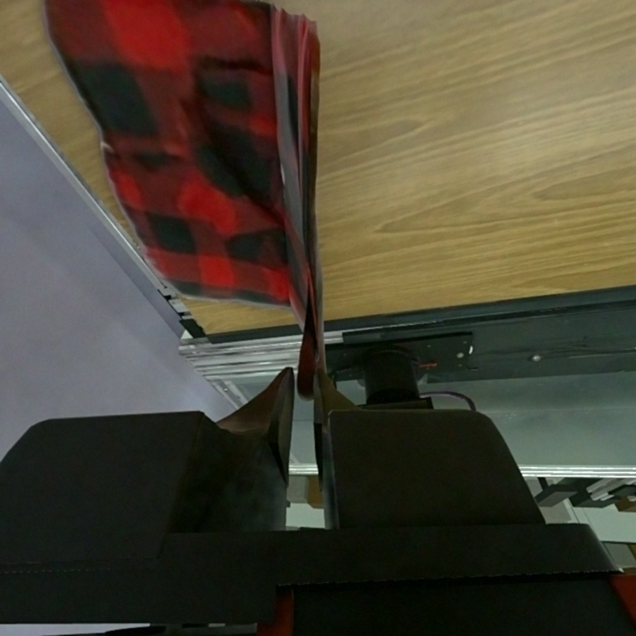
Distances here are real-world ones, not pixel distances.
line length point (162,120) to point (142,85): 19 mm.
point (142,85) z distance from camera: 173 mm.
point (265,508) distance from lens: 66 mm.
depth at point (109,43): 159 mm.
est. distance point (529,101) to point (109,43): 262 mm.
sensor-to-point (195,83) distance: 168 mm.
